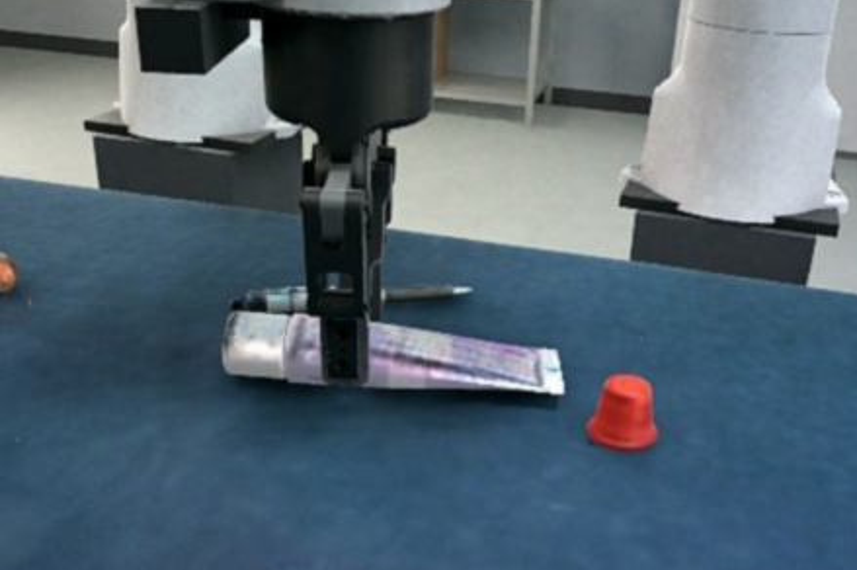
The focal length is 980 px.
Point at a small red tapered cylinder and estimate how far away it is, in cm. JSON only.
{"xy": [631, 424], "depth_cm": 45.1}
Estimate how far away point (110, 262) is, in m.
0.621
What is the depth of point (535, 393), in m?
0.500
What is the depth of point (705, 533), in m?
0.401
